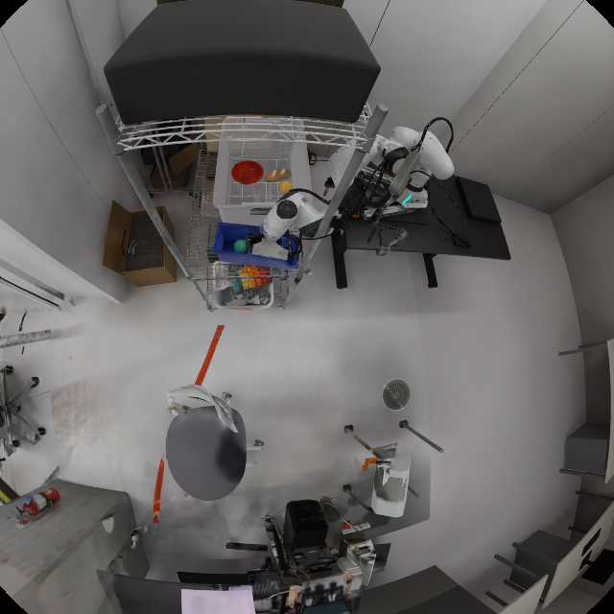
camera to point (318, 363) distance pls
Use feet.
=> 6.3
Depth to the red bowl at pixel (247, 172), please. Use feet.
=> 4.4
Please identify which of point (308, 439) and point (423, 169) is nearest the camera.
=> point (423, 169)
What is the distance between the red bowl at pixel (247, 172) and the black flat box at pixel (482, 211), measured point to point (feet)?
=> 4.7
What's the distance to the black flat box at pixel (482, 211) from the camera position (feet)?
=> 5.0
Estimate, in the real 3D scene, the distance from point (258, 470) to point (152, 229). Use feet.
=> 5.7
Between point (309, 122) and point (367, 27), which is further from where the shot was taken?
=> point (309, 122)
